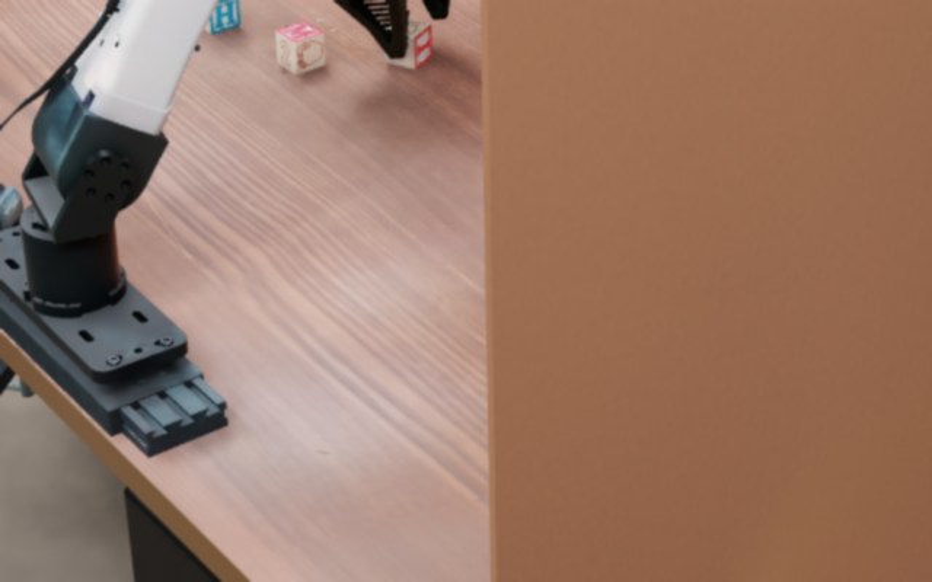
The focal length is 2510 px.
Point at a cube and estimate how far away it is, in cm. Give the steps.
Position in the image: (306, 41)
Edges: (276, 55), (324, 39)
Span in pixels = √((324 - 276)² + (55 - 39)²) = 51 px
True span ≈ 4.3 cm
Depth = focal length · true span / span in pixels = 2510 · 4.3 / 51 = 211.6 cm
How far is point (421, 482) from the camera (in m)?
1.590
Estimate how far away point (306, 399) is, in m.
1.668
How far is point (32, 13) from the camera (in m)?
2.154
